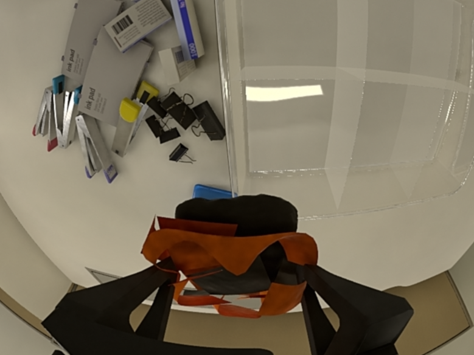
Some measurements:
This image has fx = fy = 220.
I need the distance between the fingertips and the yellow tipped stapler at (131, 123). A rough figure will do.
15 cm
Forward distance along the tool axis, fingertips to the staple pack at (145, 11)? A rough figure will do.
7 cm
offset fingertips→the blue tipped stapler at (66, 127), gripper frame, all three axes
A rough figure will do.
left: 21 cm, then up: 8 cm, then forward: 10 cm
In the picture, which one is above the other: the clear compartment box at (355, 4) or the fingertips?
the clear compartment box at (355, 4)
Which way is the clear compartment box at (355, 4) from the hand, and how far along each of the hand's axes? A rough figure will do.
right: 9 cm, then up: 17 cm, then forward: 4 cm
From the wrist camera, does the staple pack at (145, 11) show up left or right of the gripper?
left
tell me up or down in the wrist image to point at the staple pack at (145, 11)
up
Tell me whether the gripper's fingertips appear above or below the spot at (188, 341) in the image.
above
